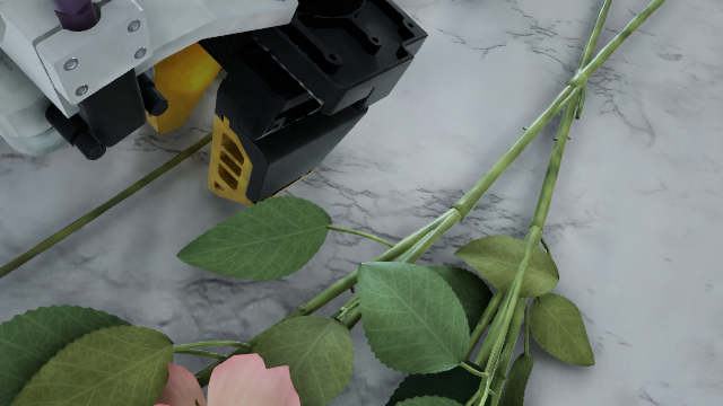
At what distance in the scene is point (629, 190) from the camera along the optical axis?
0.291 meters

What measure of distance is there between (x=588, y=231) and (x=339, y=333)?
0.458ft

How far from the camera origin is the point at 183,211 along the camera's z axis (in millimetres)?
254

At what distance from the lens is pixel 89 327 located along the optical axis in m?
0.167

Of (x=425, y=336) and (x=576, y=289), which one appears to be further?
(x=576, y=289)

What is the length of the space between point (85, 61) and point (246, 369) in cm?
8.5

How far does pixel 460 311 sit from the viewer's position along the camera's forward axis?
0.696 ft

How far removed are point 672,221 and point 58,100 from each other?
260 mm

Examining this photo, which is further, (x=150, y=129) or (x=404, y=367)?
(x=150, y=129)

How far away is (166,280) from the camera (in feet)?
0.786

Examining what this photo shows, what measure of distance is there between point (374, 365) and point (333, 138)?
88 mm

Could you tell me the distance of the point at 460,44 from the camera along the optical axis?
0.318m

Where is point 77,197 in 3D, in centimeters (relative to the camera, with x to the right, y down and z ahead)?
(-11.5, -0.2, 25.0)

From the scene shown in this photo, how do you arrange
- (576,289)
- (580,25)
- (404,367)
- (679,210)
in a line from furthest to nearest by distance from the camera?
(580,25) > (679,210) > (576,289) > (404,367)

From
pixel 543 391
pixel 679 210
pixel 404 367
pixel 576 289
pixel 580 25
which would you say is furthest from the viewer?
pixel 580 25

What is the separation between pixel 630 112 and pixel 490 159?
8.4 cm

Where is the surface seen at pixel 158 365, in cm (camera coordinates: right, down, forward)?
(-5.5, 4.4, 16.8)

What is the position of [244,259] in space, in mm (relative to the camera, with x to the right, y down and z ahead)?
(-38, 19, 204)

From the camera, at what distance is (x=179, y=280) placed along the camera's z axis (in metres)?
0.240

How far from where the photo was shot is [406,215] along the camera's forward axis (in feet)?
0.878

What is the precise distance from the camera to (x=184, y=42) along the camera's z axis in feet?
0.480

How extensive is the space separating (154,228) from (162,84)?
5.8cm

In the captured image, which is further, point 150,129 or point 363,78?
point 150,129
